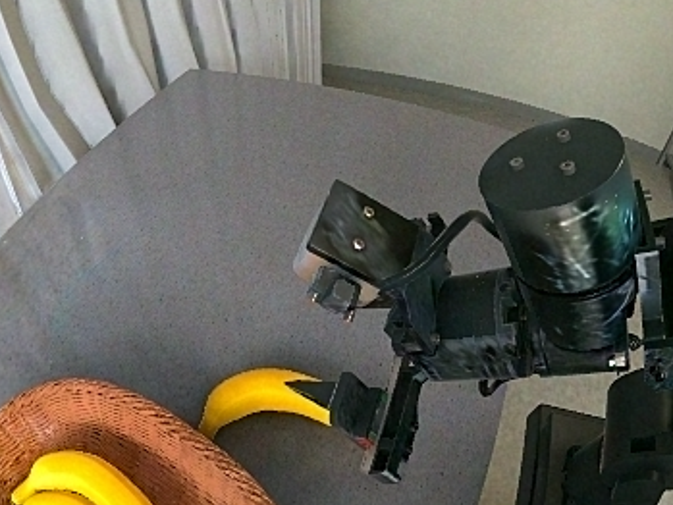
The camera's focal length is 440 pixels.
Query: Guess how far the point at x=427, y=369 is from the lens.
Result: Close to 0.222 m.
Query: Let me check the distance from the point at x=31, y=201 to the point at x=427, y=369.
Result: 0.726 m or so.
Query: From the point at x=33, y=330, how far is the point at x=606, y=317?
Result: The distance is about 0.585 m.
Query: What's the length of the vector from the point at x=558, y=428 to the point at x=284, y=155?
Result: 0.562 m
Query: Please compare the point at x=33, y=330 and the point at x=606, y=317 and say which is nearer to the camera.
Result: It looks like the point at x=606, y=317 is nearer.
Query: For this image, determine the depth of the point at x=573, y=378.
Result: It's roughly 1.337 m from the lens.
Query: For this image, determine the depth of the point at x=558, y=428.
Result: 0.339 m, roughly.
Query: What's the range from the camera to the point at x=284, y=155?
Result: Looks like 0.713 m.
